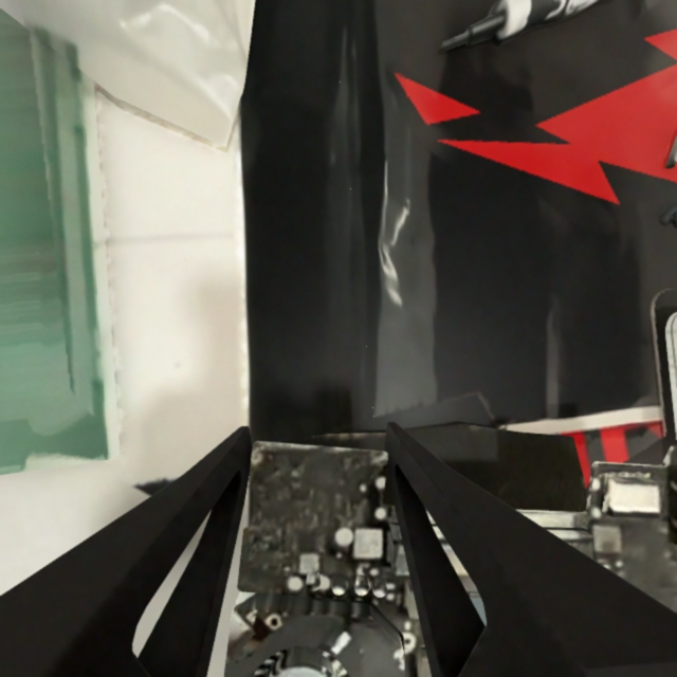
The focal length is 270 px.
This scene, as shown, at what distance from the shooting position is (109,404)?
135 millimetres

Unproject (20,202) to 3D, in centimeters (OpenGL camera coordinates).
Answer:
(-16.2, 6.9, -13.7)

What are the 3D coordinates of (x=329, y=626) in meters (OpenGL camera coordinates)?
(-0.003, -0.103, -0.096)

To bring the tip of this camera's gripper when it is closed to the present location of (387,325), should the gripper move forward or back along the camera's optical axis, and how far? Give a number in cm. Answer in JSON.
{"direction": "forward", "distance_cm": 4.8}

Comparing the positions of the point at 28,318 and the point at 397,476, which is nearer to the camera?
the point at 397,476

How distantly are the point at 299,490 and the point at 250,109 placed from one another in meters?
0.20

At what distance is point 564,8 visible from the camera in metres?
0.16

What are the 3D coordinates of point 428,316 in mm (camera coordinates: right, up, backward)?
(52, 12, -154)

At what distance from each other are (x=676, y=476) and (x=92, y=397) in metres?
0.26

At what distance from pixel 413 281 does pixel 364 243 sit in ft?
0.12

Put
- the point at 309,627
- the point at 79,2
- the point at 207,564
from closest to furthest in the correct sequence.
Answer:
the point at 207,564, the point at 309,627, the point at 79,2

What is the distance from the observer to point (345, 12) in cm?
16.5

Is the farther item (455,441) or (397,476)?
(455,441)

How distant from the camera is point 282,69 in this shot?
0.525 ft

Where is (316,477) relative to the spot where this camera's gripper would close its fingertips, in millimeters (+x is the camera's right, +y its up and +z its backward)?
(-1, -14, 4)

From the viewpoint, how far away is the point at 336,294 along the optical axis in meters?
0.15

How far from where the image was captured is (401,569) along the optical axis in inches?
3.82

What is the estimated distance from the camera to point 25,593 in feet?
0.12

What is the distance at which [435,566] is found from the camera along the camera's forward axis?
0.08 metres

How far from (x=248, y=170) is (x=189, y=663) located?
0.642 ft

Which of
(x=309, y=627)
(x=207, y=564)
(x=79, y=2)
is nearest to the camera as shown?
(x=207, y=564)

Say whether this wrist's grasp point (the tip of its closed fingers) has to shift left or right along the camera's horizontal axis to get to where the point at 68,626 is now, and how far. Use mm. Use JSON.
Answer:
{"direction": "left", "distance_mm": 27}

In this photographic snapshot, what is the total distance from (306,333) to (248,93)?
146 mm

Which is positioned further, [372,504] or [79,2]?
[79,2]

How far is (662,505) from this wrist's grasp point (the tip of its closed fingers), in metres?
0.14

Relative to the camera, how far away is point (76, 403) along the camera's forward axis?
5.18 inches
